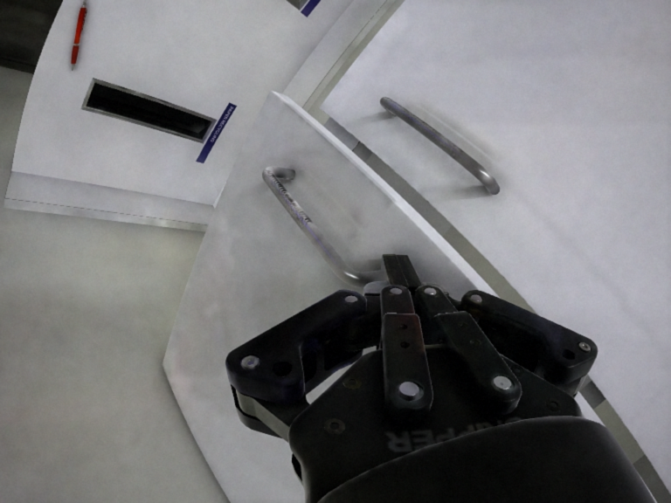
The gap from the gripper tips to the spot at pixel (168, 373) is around 43.0 centimeters.
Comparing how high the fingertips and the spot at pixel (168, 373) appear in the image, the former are higher.
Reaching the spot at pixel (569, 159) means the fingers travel 11.9 centimeters right, 6.5 centimeters up and 2.4 centimeters forward.
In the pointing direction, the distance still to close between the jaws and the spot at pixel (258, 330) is 6.5 centimeters.
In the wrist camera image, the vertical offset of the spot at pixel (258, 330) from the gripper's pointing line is 8.9 centimeters down.
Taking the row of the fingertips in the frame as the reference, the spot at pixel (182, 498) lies below it.
